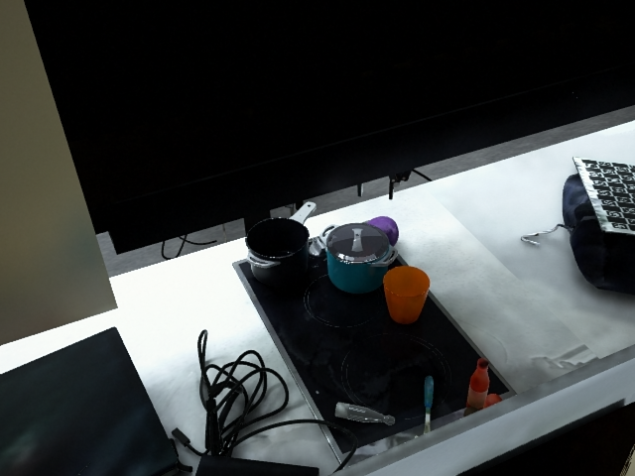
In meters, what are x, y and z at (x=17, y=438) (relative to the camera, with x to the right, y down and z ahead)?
(-0.415, 0.278, 0.938)

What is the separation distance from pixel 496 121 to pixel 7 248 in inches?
15.94

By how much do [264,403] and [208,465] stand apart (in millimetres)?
143

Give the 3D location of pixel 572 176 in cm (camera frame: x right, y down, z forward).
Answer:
(56.2, -13.6, 149.2)

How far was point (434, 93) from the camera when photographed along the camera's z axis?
583 millimetres

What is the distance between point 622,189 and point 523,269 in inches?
11.12

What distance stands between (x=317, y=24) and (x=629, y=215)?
966 millimetres

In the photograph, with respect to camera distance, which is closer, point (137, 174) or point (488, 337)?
point (137, 174)

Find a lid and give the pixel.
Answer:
(358, 247)

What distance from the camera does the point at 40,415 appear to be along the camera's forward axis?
95.9cm

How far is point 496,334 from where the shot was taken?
115.2 centimetres

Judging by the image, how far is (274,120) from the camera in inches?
21.81

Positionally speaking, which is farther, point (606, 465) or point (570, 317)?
point (606, 465)

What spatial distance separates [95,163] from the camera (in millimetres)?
513

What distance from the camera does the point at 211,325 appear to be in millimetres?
1189

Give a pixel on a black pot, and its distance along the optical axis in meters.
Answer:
[289,239], 1.308 meters

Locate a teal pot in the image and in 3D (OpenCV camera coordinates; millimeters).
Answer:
(347, 274), at (53, 64, 1193)

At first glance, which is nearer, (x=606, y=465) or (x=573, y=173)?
(x=606, y=465)

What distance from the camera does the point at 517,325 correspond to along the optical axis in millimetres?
1166

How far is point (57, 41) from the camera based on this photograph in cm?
40.2

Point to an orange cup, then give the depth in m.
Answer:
(404, 295), 1.199 m
